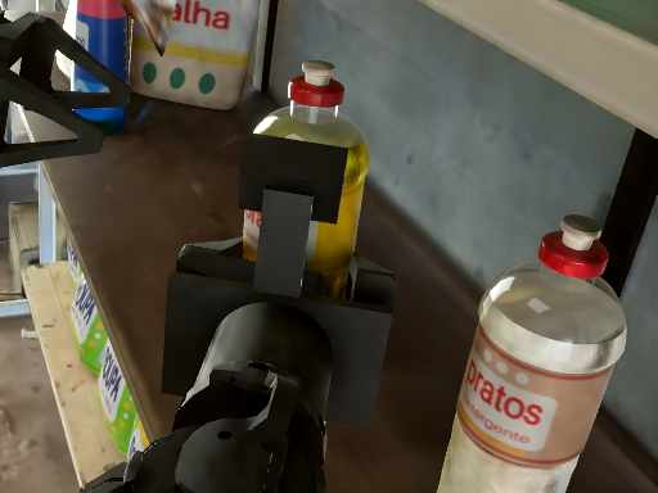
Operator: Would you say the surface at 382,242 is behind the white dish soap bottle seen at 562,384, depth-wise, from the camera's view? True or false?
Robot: true
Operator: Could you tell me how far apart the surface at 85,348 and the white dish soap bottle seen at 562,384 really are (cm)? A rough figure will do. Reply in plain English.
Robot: 85 cm
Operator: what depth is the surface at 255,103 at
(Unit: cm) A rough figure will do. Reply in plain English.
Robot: Maybe 111 cm.
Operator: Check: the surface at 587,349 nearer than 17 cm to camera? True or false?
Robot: false
